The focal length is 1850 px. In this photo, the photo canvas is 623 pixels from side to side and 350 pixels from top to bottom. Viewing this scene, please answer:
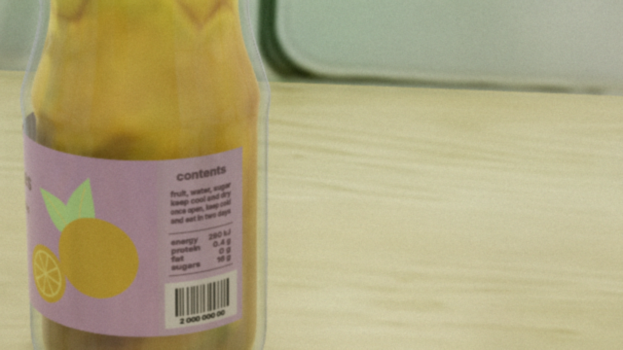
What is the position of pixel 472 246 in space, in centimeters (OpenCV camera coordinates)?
(5.0, 2.2, 57.2)

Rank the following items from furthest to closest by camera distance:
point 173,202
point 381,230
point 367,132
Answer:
point 367,132 > point 381,230 > point 173,202

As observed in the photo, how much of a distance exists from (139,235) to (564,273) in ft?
0.536

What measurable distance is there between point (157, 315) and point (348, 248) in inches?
5.28

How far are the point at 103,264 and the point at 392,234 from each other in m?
0.159

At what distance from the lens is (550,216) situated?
59.9 cm

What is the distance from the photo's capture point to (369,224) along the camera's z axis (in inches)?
23.21

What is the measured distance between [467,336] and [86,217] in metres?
0.122

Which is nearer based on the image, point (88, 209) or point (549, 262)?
point (88, 209)

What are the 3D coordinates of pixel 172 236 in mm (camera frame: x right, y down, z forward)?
(-33, 15, 438)

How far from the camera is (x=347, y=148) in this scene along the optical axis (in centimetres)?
66.5

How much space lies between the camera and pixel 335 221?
592mm

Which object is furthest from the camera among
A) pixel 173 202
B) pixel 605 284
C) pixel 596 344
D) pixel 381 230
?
pixel 381 230

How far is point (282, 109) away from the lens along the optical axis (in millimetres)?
711

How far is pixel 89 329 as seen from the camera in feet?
1.467

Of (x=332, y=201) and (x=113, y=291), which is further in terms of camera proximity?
(x=332, y=201)

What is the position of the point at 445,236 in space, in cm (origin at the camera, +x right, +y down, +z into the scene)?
(4.2, 1.9, 57.9)

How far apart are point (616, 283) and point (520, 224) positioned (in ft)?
0.181

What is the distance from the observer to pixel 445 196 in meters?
0.616

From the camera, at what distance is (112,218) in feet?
1.431

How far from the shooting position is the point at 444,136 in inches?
26.77

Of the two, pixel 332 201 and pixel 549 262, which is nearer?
pixel 549 262

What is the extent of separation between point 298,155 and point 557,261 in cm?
12.9
